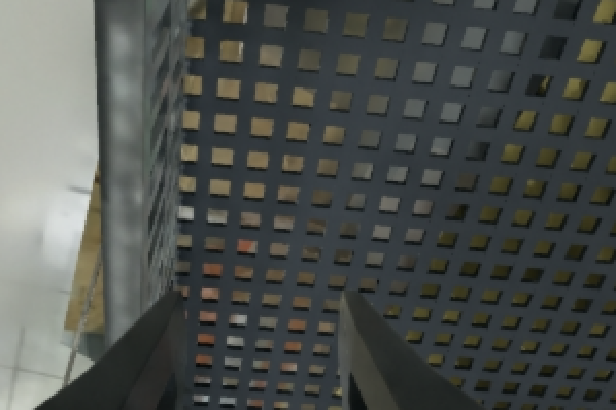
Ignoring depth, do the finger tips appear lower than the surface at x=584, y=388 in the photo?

no

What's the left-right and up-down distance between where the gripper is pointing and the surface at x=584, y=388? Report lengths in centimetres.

17 cm right, 17 cm down

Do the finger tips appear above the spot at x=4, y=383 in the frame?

yes

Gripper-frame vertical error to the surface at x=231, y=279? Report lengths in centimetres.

10 cm down

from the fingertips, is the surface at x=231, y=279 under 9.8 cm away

no

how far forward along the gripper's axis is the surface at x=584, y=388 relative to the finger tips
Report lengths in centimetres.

14 cm

